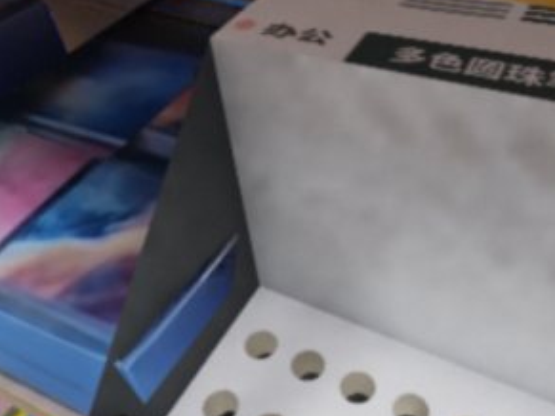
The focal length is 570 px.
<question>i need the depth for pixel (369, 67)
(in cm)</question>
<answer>13.4 cm</answer>
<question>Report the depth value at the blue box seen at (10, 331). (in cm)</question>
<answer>19.6 cm</answer>
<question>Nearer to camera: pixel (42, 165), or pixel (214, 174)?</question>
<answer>Pixel (214, 174)</answer>
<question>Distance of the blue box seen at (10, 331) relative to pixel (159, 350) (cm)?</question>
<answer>5.6 cm</answer>
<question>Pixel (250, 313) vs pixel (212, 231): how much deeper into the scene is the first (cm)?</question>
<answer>2.9 cm</answer>
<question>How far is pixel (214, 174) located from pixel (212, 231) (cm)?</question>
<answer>2.0 cm</answer>
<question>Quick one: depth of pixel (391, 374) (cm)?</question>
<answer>18.7 cm</answer>
